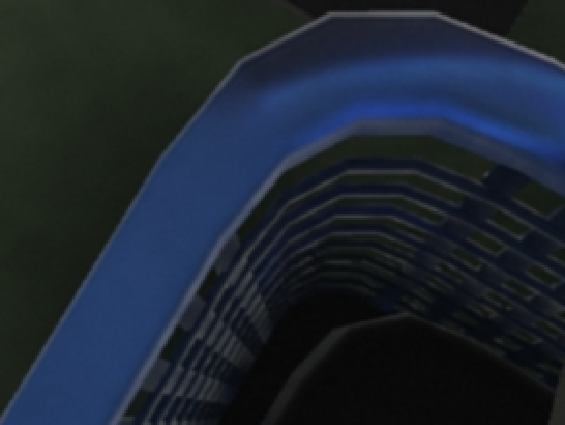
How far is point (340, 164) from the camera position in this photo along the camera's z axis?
0.35 m

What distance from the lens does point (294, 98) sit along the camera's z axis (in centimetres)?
29.9

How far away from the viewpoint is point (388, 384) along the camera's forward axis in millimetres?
485

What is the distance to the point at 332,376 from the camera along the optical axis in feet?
1.61

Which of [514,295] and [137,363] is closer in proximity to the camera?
[137,363]

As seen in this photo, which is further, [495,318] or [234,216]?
[495,318]

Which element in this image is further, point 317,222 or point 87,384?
point 317,222

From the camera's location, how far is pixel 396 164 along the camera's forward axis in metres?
0.35

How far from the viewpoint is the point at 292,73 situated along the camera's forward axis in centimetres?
29.9

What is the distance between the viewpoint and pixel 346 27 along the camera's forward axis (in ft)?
0.99

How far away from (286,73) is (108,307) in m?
0.07

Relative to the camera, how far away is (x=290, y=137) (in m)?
0.30

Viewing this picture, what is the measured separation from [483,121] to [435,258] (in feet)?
0.58

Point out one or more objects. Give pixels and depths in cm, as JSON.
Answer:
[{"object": "blue crate", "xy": [336, 98], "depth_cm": 29.9}]

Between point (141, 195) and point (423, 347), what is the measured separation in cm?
21.9

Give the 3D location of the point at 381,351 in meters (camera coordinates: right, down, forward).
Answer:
(0.039, 0.054, 0.489)

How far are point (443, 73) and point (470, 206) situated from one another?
0.293 ft

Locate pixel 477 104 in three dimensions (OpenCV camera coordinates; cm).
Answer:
(4.7, -2.6, 30.0)
